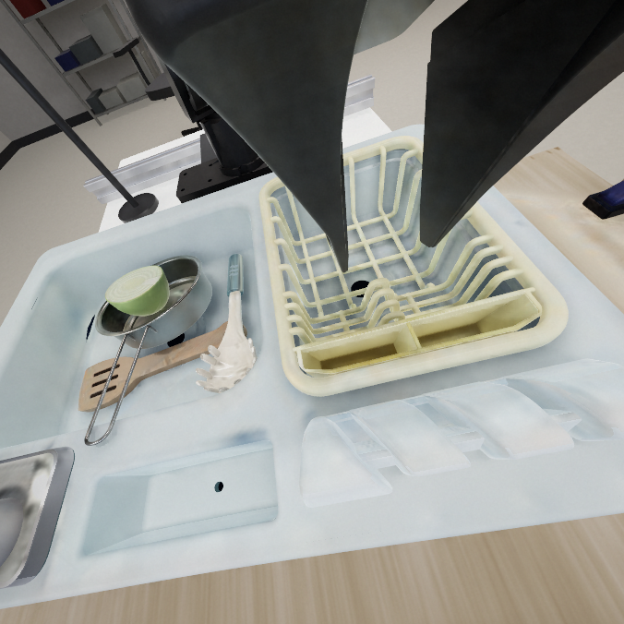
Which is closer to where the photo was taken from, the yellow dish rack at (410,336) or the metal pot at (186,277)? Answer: the yellow dish rack
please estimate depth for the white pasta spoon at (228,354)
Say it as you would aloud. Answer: one hundred sixty-seven millimetres
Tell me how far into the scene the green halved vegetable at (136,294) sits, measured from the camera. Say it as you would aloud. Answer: one hundred ninety-six millimetres
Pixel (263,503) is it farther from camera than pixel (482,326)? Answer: no
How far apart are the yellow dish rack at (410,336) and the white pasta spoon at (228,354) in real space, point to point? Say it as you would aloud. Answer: one hundred eighteen millimetres
